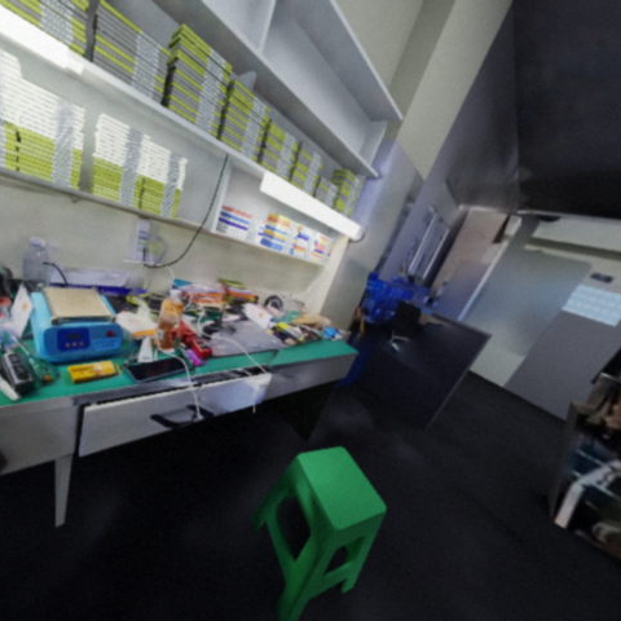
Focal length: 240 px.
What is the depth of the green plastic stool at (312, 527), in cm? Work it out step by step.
Actual size ≈ 52.8 cm
Endpoints: (282, 476), (348, 589)
Apparent size = sqrt((348 - 282)^2 + (589 - 476)^2) = 131 px
Depth = focal length * actual size / apparent size = 240 * 52.8 / 131 = 96.7 cm
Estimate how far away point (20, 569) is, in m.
0.783
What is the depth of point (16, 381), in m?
0.499
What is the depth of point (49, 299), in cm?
66.2
